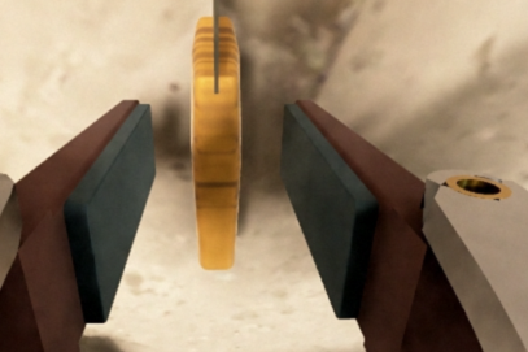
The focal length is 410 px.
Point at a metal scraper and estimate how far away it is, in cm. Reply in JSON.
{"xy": [217, 47], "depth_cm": 9.0}
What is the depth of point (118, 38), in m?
0.132
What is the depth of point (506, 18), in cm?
13.2
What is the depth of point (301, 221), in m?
0.085
